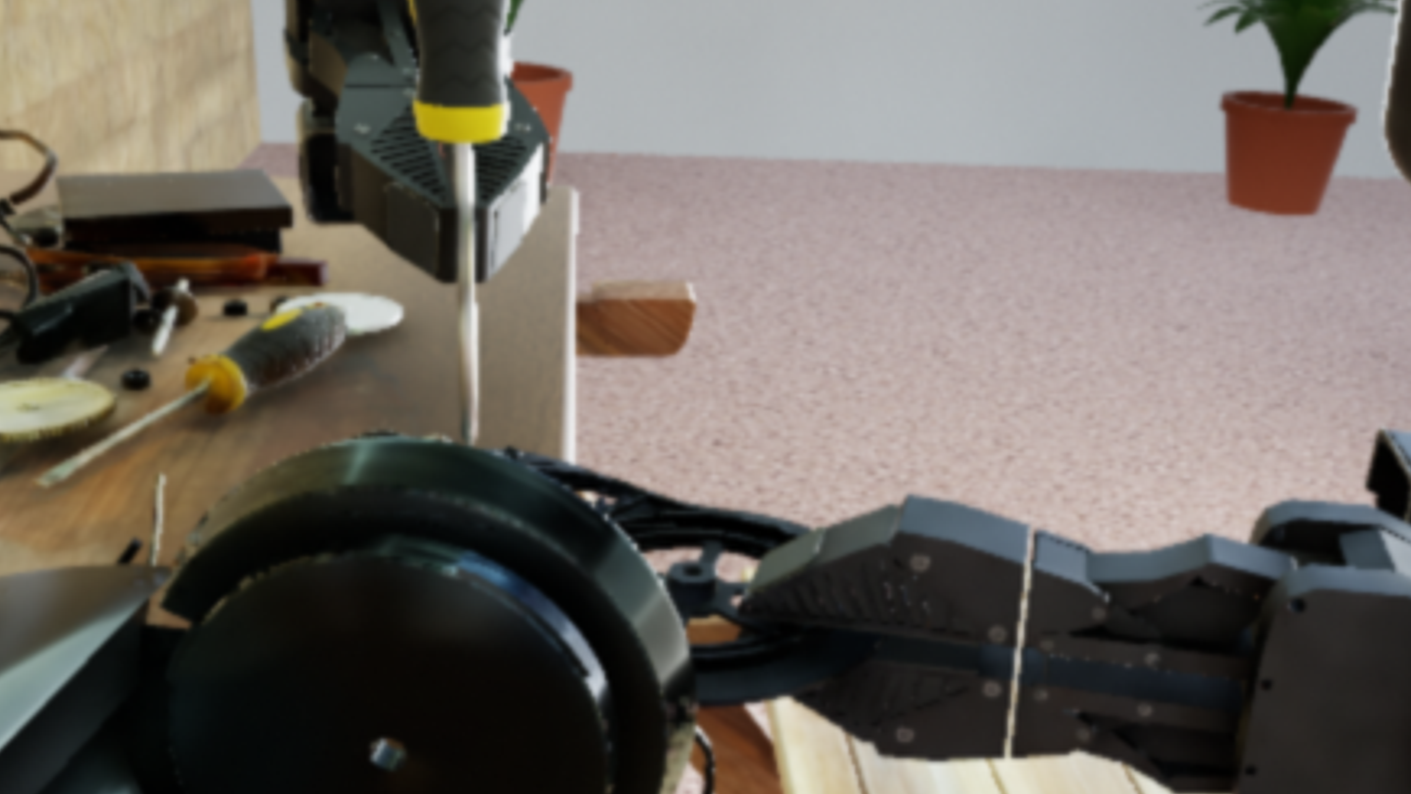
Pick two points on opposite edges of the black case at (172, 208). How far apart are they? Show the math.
Physical size ≈ 14.9 cm
Opposite edges: (42, 205), (292, 212)
Apparent size = √((292 − 42)² + (212 − 205)²) = 250 px
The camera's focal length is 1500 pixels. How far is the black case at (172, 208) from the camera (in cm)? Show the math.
Distance = focal length × physical size ÷ apparent size = 1500 × 14.9 ÷ 250 = 89.4 cm
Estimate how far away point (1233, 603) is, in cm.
38.0
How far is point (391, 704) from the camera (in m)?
0.328
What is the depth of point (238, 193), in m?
0.897
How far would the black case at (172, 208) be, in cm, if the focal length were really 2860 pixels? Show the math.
Distance = focal length × physical size ÷ apparent size = 2860 × 14.9 ÷ 250 = 170.5 cm
